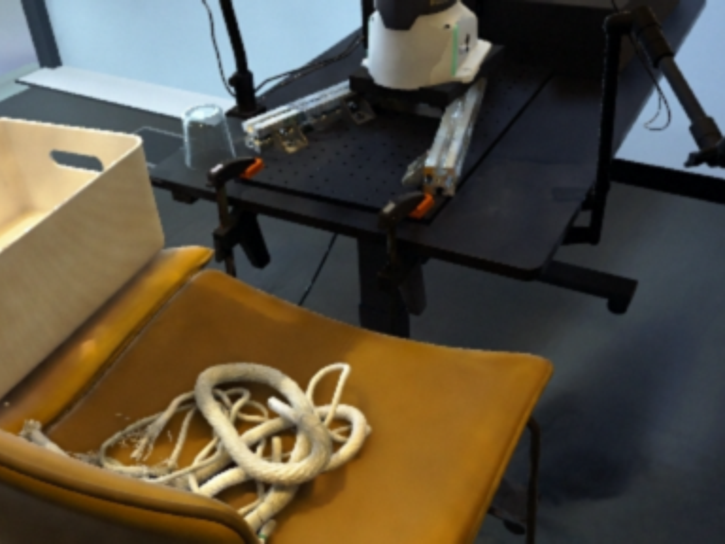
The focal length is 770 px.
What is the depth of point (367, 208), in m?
1.01
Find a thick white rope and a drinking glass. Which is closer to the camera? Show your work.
Thick white rope: at (312, 463), depth ≈ 70.1 cm
Drinking glass: at (208, 140), depth ≈ 113.1 cm
Compare the depths: 70.1 < 113.1
Answer: thick white rope
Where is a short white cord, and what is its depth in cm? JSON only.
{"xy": [165, 418], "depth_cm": 80.2}
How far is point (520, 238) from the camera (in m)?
0.93
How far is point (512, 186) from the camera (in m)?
1.03
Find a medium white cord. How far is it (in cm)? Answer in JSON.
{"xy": [102, 458], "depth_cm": 76.1}
